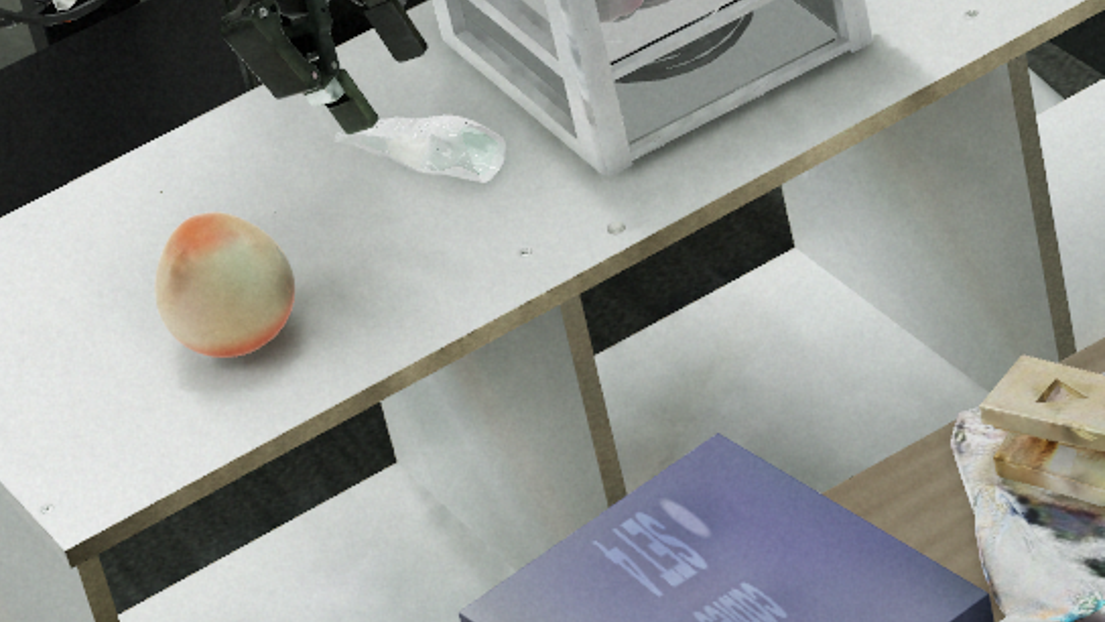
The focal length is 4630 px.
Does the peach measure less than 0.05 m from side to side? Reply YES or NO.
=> NO.
